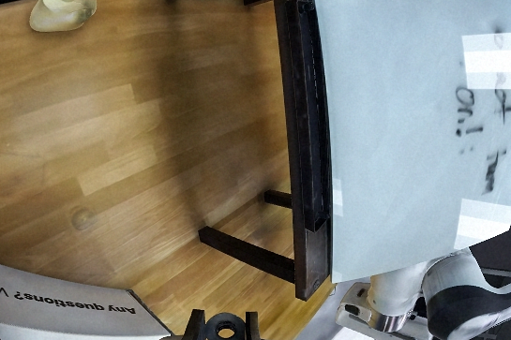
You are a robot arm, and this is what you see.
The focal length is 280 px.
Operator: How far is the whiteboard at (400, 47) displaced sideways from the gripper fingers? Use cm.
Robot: Right 15.7 cm
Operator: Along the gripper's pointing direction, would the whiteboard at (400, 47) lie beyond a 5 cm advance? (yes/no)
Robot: Yes
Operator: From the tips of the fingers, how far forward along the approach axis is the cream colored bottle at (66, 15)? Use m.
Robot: 0.051 m
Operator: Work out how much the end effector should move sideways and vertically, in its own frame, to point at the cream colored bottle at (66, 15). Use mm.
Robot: Left 150 mm, up 221 mm
